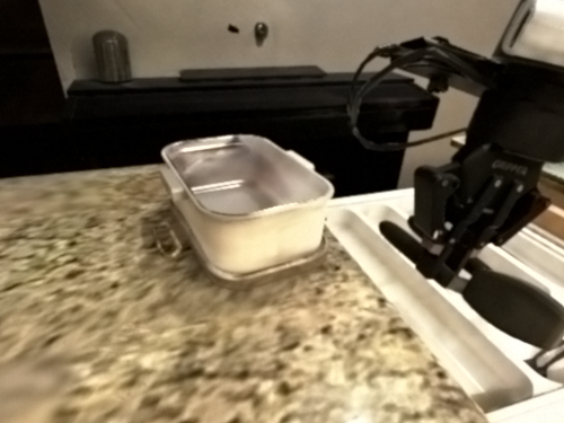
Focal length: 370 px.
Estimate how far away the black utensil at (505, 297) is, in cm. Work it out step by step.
True span ≈ 4.2 cm
Opposite edges: (489, 324), (518, 277)
Apparent span = √((518 - 489)² + (324 - 277)²) = 55 px
Depth = focal length · true span / apparent span = 370 · 4.2 / 55 = 28.3 cm
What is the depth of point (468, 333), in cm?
38.5
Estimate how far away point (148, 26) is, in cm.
141.8
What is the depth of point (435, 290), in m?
0.428
